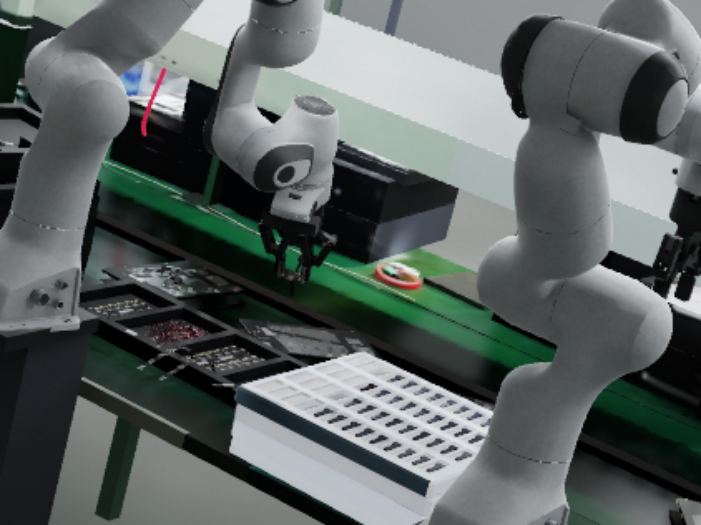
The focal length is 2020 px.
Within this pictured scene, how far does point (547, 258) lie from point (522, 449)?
275 mm

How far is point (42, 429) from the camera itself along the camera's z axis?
297.8 cm

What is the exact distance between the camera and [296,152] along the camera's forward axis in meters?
3.156

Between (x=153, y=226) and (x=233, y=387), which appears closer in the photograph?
(x=233, y=387)

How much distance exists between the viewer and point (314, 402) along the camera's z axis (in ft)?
9.828

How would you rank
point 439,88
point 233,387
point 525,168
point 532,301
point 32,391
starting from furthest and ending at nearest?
point 439,88 > point 233,387 > point 32,391 > point 532,301 > point 525,168

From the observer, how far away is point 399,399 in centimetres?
309.1

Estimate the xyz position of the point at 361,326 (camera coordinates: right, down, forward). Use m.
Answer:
(0.020, 0.121, 3.813)

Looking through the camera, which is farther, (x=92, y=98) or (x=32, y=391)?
(x=32, y=391)

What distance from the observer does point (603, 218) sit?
231.1 cm

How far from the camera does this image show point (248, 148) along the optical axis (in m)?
3.153

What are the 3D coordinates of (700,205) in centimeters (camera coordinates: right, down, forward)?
(46.6, -7.6, 269.0)

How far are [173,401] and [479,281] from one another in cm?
80.2

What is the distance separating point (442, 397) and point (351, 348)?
17.66 inches

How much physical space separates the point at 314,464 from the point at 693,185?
683 mm

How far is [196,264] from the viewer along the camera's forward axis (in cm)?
379.7

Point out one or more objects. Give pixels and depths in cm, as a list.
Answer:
- white tray (281,396): 297.4 cm

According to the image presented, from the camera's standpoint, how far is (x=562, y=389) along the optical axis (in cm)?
244.8
